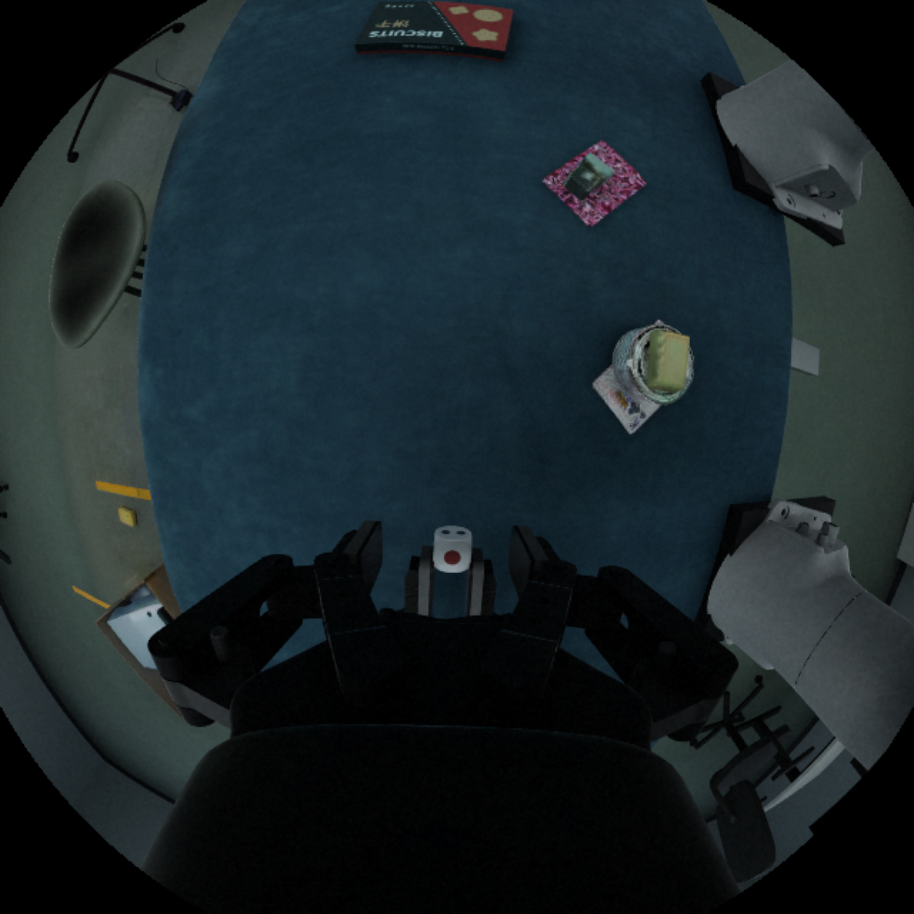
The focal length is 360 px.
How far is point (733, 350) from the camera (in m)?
0.255
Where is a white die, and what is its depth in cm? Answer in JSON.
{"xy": [450, 550], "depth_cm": 15.7}
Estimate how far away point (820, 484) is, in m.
1.053
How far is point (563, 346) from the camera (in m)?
0.258
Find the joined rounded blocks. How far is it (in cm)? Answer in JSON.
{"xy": [584, 172], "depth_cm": 20.3}
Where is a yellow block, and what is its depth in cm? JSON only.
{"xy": [671, 344], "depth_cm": 20.5}
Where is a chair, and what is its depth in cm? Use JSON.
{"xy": [87, 306], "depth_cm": 46.9}
